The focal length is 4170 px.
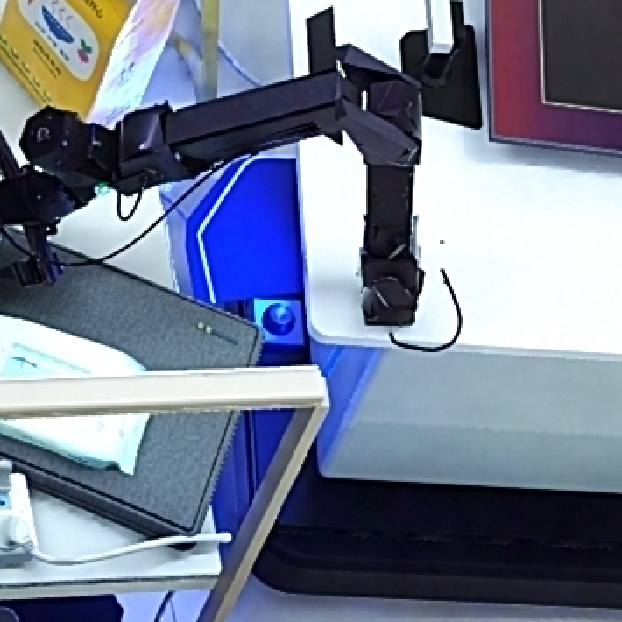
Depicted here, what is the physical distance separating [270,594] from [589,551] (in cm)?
39.6

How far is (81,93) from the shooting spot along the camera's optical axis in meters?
4.420

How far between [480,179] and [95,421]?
58.3 centimetres

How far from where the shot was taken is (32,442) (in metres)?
4.268

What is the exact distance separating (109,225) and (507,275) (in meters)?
0.440

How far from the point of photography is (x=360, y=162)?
4.576 meters

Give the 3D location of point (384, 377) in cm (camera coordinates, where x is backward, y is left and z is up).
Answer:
(-483.2, -8.5, -7.7)

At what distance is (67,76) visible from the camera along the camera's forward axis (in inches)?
174.17

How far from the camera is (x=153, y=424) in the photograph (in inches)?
169.82

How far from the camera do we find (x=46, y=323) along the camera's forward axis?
4.354 m

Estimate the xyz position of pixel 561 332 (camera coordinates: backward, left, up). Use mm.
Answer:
(-4526, -272, -23)

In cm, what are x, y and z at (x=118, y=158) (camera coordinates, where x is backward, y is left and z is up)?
(-423.0, 19.5, 15.4)

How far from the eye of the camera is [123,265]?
4.444 m

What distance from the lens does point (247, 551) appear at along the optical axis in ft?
13.669

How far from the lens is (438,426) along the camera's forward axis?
494.7 cm
